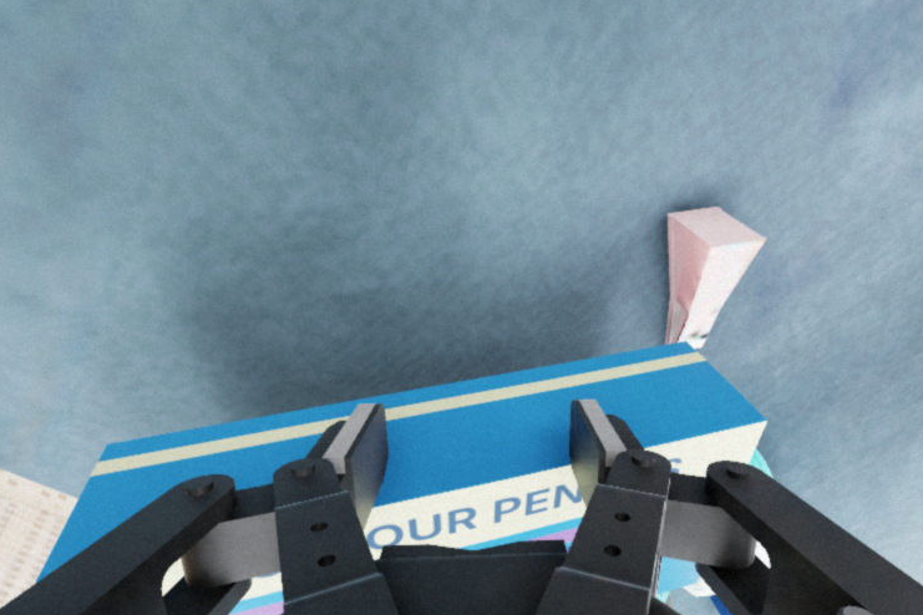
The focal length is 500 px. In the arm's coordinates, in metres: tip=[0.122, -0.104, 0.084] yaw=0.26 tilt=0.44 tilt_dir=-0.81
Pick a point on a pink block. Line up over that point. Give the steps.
Pink block: pixel (701, 267)
Spot straight below the gripper: (432, 284)
Offset right in the image ≈ 0.112 m
Offset up in the image ≈ 0.009 m
Image right, in the arm's axes = (cos(yaw), sin(yaw)) = (cos(0.26), sin(0.26)) = (0.966, 0.257)
Image up, in the arm's axes = (-sin(yaw), cos(yaw)) = (-0.257, 0.966)
Move = offset right × image right + offset up × image up = 0.112 × (0.966, 0.257) + 0.009 × (-0.257, 0.966) = (0.106, 0.037) m
Goal = tip + move = (0.122, -0.104) + (0.106, 0.037) = (0.228, -0.067) m
Length of the move = √(0.106² + 0.037²) = 0.112 m
Lined up before the move (within 0.02 m)? 0.112 ≥ 0.02, so no
